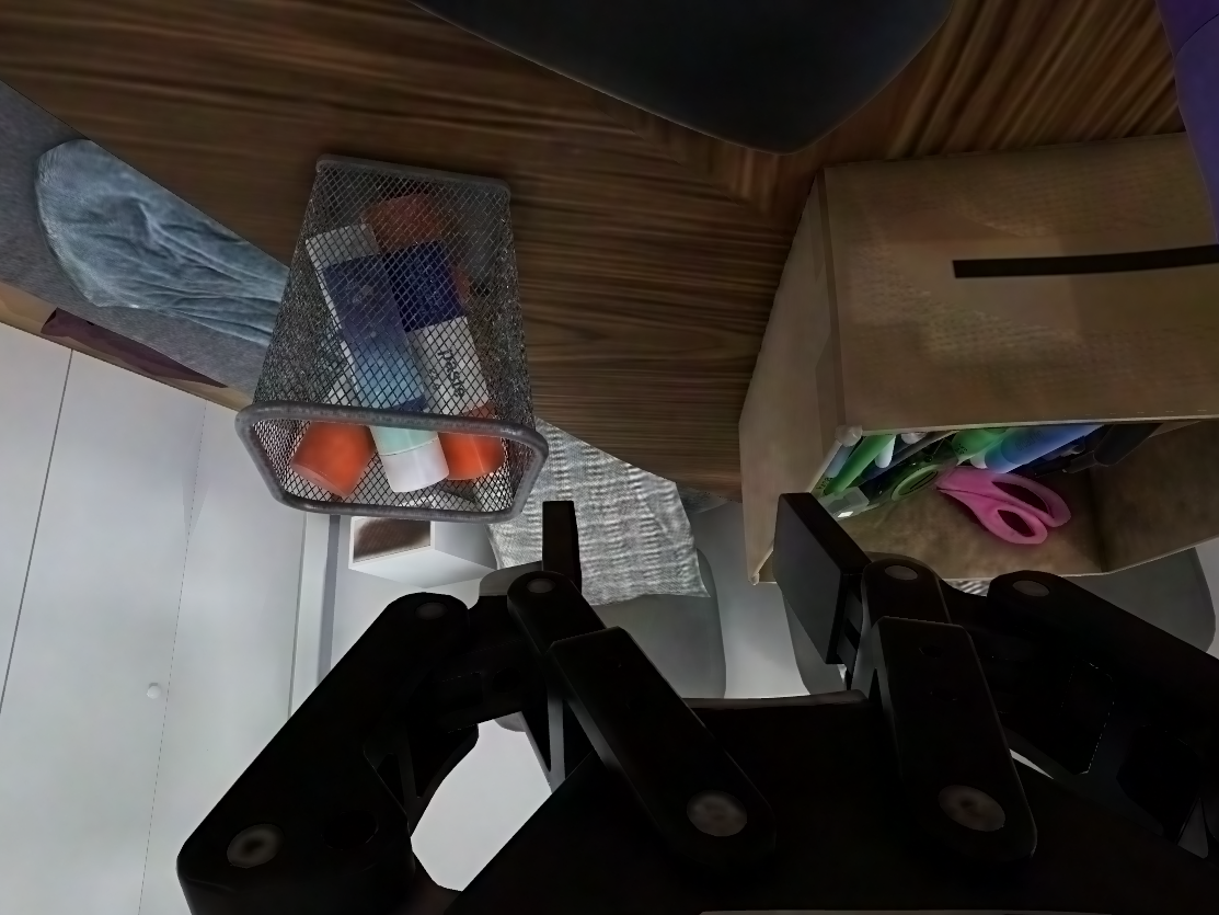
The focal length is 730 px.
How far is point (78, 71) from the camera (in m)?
0.228
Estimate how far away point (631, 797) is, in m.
0.080
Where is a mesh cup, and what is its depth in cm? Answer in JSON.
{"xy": [481, 229], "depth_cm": 29.2}
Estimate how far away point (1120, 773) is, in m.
0.105
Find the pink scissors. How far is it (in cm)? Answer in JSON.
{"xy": [967, 487], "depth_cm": 42.7}
